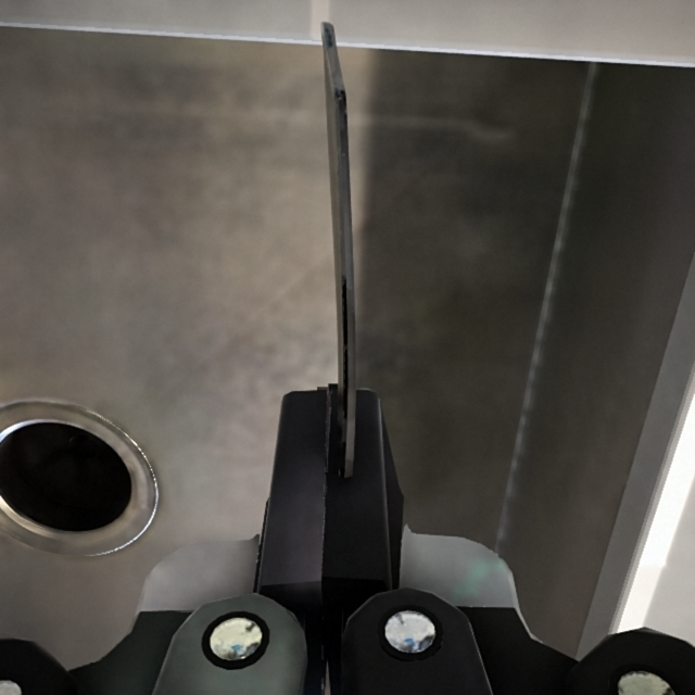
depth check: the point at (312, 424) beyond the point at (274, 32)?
No.
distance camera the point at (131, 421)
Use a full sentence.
The camera depth at the point at (131, 421) is 16.9 inches.
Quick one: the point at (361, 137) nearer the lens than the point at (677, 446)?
No.
